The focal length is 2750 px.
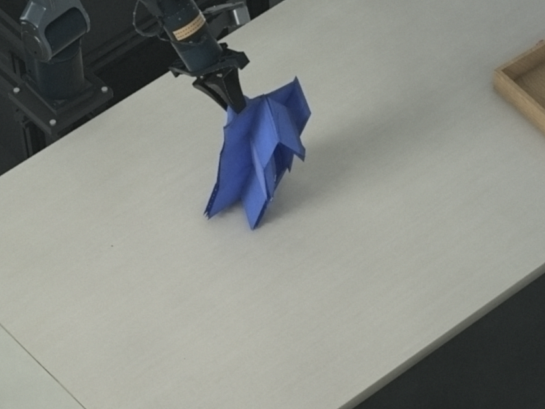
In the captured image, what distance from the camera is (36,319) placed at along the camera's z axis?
4103mm

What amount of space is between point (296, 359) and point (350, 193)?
33.3 centimetres

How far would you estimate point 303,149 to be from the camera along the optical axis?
4078mm

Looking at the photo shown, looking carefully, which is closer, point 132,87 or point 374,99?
point 374,99

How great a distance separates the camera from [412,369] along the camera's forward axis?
4956 millimetres

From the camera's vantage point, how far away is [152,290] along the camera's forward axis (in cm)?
413.1

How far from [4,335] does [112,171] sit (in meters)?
0.354

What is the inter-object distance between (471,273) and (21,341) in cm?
68.0

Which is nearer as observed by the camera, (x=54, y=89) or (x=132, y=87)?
(x=54, y=89)

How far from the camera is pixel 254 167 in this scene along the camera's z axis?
4186mm

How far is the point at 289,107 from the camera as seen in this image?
4137mm

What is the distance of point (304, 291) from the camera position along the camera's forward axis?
4118mm

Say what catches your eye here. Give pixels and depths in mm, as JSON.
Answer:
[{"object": "blue cloth", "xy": [276, 139], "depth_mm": 4030}]

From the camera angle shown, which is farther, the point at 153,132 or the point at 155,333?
the point at 153,132

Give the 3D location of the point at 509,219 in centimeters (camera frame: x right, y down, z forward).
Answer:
(36.2, 2.3, 419.4)

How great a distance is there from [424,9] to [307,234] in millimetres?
515

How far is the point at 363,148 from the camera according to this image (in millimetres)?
4302

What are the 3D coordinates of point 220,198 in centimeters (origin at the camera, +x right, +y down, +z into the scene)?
(-7.8, -0.8, 417.6)
